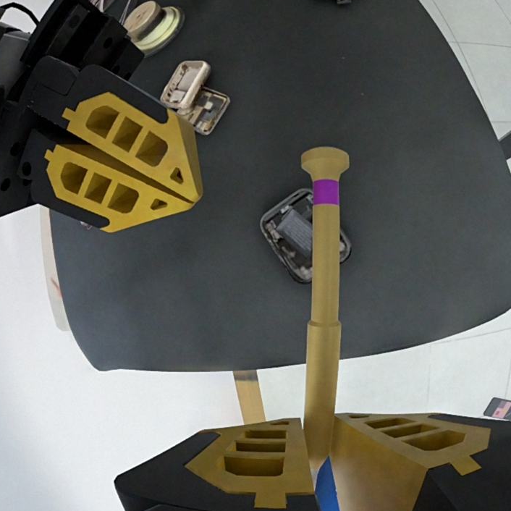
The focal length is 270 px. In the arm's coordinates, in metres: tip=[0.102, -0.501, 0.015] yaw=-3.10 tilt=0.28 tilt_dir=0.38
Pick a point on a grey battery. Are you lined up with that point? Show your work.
Grey battery: at (298, 239)
Where the gripper would land: (334, 349)
Offset right in the image ≈ -0.020 m
Offset up in the image ≈ 0.066 m
Image right, in the arm's axes = (cos(yaw), sin(yaw)) = (cos(-3.10), sin(-3.10)) = (-0.999, -0.042)
Image up, in the arm's axes = (-sin(yaw), cos(yaw)) = (0.042, -0.999)
Move = offset right * image right + offset up * image up = -0.020 * (-0.999, -0.042) + 0.066 * (0.042, -0.999) = (0.023, -0.065) m
Target = tip + move = (0.102, -0.501) + (0.023, -0.065) = (0.125, -0.566) m
Length of the move = sqrt(0.023^2 + (-0.065)^2) = 0.069 m
Lined up (within 0.02 m)? 0.069 >= 0.02, so no
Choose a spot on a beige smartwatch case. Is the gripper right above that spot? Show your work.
Beige smartwatch case: at (195, 74)
Where the gripper would land: (334, 349)
Offset right in the image ≈ -0.097 m
Offset up in the image ≈ 0.190 m
Image right, in the arm's axes = (cos(yaw), sin(yaw)) = (cos(-3.10), sin(-3.10)) = (-0.999, -0.042)
Image up, in the arm's axes = (-sin(yaw), cos(yaw)) = (0.042, -0.999)
Move = offset right * image right + offset up * image up = -0.097 * (-0.999, -0.042) + 0.190 * (0.042, -0.999) = (0.105, -0.186) m
Target = tip + move = (0.102, -0.501) + (0.105, -0.186) = (0.207, -0.687) m
Length of the move = sqrt(0.105^2 + (-0.186)^2) = 0.214 m
Lined up (within 0.02 m)? 0.214 >= 0.02, so no
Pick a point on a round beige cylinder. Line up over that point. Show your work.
Round beige cylinder: at (152, 30)
Where the gripper would land: (334, 349)
Offset right in the image ≈ -0.146 m
Offset up in the image ≈ 0.254 m
Image right, in the arm's axes = (cos(yaw), sin(yaw)) = (cos(-3.10), sin(-3.10)) = (-0.999, -0.042)
Image up, in the arm's axes = (-sin(yaw), cos(yaw)) = (0.042, -0.999)
Move = offset right * image right + offset up * image up = -0.146 * (-0.999, -0.042) + 0.254 * (0.042, -0.999) = (0.157, -0.248) m
Target = tip + move = (0.102, -0.501) + (0.157, -0.248) = (0.259, -0.749) m
Length of the move = sqrt(0.157^2 + (-0.248)^2) = 0.294 m
Lined up before the move (within 0.02 m)? 0.294 >= 0.02, so no
